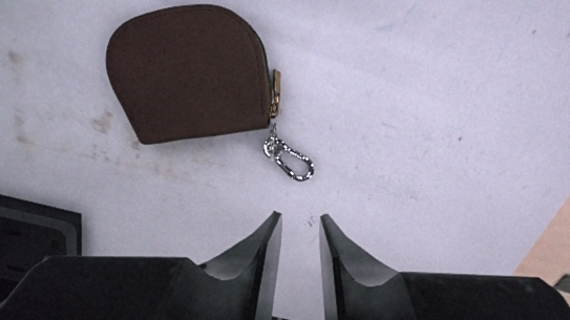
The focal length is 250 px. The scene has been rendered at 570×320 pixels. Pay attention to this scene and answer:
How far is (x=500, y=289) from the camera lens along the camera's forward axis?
31mm

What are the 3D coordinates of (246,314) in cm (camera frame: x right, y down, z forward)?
(-1.1, 4.5, 7.7)

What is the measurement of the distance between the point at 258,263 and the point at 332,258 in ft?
0.084

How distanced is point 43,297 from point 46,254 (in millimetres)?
277

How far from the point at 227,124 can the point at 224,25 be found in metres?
0.064

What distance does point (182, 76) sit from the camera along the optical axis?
0.174 m

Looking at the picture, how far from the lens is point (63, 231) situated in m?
0.227

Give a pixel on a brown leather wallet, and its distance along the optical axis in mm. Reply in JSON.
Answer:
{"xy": [168, 56], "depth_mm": 171}

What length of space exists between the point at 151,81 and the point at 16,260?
0.213 metres

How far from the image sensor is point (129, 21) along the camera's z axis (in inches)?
6.58

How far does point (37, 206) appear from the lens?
248 millimetres

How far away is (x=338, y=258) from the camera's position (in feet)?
0.282

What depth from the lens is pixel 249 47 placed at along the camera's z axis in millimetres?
165

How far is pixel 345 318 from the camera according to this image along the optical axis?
0.075 meters

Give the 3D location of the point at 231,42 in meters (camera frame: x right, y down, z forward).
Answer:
(-0.035, -0.077, 0.164)

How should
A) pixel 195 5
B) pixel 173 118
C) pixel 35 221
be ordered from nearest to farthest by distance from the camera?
pixel 195 5 → pixel 173 118 → pixel 35 221

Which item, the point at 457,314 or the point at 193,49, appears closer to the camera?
the point at 457,314

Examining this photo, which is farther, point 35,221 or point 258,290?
point 35,221
